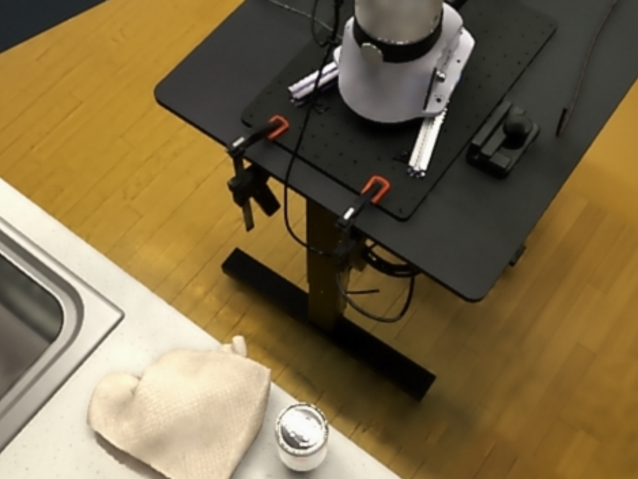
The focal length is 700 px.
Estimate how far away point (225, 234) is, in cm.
191.8
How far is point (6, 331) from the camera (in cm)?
101.4
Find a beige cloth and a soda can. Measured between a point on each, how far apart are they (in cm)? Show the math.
Beige cloth: at (180, 421), depth ≈ 77.9 cm
Soda can: at (304, 427), depth ≈ 72.8 cm
Gap across the image ≈ 13.9 cm
Depth gap = 77.9 - 72.8 = 5.1 cm
Distance = √(gap across the image² + depth gap²) = √(13.9² + 5.1²) = 14.8 cm
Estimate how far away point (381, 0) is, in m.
0.82
